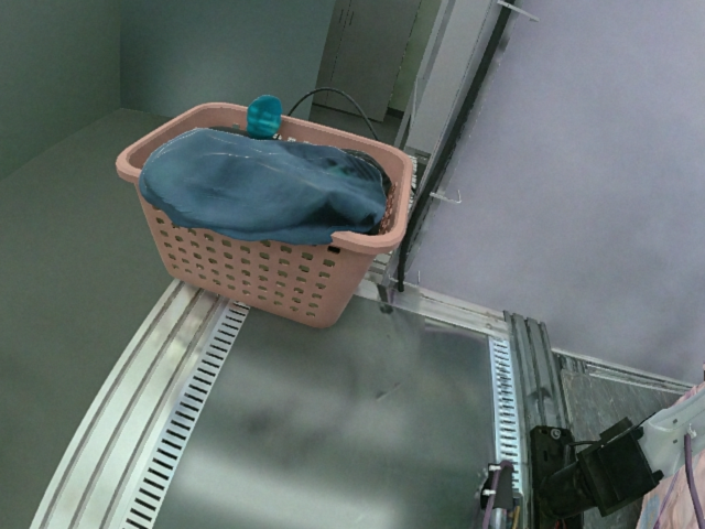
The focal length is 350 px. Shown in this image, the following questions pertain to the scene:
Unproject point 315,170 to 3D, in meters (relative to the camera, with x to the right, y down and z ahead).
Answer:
(-0.037, -0.095, 0.346)

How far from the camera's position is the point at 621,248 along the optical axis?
0.44 m

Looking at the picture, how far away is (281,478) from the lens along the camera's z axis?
11.79 inches

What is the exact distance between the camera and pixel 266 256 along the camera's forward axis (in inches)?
14.70

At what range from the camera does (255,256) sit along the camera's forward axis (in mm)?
368

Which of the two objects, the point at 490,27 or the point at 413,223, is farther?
the point at 413,223

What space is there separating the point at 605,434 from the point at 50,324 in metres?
1.64

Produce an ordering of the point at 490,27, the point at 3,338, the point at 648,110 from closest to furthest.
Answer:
the point at 490,27
the point at 648,110
the point at 3,338

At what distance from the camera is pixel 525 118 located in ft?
1.21

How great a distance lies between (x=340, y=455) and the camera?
333 mm

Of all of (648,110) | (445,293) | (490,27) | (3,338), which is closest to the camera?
(490,27)

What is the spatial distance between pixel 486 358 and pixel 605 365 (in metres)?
0.36

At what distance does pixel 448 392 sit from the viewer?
42.0 centimetres

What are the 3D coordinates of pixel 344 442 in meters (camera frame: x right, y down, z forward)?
(-0.009, 0.189, 0.345)

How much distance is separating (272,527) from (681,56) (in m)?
0.70

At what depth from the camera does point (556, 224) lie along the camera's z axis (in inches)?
17.59

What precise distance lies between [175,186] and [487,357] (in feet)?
1.48

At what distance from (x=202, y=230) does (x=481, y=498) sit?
44.0 cm

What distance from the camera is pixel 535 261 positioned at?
49.4 cm

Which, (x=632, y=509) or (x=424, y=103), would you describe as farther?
(x=424, y=103)

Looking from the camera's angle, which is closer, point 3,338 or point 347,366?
point 347,366

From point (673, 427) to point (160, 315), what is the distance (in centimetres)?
58.0

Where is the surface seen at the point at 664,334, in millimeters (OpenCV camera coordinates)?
(656, 147, 530)
